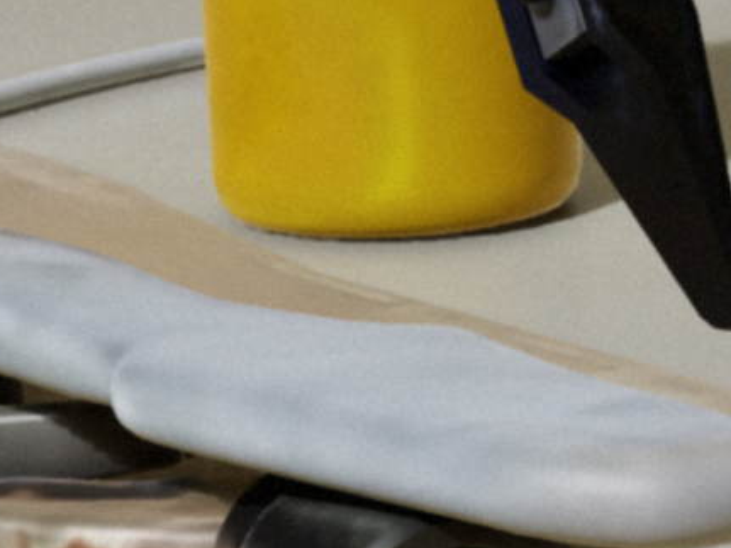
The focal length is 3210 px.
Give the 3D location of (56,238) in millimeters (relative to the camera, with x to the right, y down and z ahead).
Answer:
(-49, -6, 514)

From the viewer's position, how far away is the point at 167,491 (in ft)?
1.059

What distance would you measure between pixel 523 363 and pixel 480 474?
0.029 meters

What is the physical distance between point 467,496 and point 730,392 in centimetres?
15.4

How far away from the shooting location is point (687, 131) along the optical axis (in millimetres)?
357

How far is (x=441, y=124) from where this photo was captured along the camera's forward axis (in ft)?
1.744

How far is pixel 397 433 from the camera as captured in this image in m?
0.266

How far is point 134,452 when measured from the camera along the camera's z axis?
1.084ft

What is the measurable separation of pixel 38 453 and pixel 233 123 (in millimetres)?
220

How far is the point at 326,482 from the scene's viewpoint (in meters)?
0.274

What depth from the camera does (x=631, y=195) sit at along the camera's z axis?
36.8 cm

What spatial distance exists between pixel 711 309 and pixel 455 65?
17.3cm

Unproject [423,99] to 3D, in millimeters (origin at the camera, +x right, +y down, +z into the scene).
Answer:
(10, -29, 530)

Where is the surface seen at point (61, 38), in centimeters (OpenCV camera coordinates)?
(-7.3, -5.6, 76.9)

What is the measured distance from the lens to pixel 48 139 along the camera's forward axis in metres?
0.641

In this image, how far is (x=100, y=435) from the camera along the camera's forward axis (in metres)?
0.329
